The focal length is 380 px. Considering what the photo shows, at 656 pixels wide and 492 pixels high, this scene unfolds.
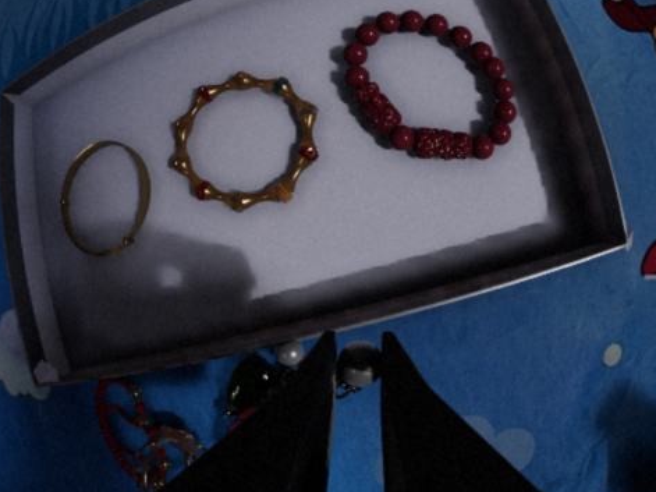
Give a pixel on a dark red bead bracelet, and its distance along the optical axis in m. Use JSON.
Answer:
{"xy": [431, 145], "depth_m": 0.160}

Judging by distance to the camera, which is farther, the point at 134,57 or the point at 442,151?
the point at 134,57

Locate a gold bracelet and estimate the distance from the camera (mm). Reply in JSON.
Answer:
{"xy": [277, 195], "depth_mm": 168}

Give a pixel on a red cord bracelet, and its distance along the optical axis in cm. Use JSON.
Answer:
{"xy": [142, 421], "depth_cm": 17.3}

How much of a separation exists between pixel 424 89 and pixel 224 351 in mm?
149

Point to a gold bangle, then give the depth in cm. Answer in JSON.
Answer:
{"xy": [75, 163], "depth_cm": 18.2}

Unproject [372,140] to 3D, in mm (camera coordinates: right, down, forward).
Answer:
(20, -49, 173)

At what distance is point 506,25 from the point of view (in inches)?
6.67

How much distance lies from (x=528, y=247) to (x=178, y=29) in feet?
0.717

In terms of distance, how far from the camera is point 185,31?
0.605ft

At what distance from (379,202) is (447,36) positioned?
0.096 m

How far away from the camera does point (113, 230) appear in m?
0.184

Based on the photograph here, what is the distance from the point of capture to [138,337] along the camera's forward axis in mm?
181

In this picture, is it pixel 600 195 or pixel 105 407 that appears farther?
pixel 105 407

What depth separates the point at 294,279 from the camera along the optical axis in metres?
0.175

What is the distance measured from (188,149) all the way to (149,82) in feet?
0.168

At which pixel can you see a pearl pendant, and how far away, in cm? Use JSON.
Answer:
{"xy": [351, 360], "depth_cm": 10.1}

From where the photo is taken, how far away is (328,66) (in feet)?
0.579

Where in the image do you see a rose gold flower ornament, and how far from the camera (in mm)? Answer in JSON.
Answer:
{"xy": [188, 443], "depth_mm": 170}

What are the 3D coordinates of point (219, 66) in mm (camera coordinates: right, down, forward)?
(-57, -94, 181)

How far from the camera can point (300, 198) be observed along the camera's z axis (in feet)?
0.576

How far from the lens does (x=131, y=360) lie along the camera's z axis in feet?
0.580
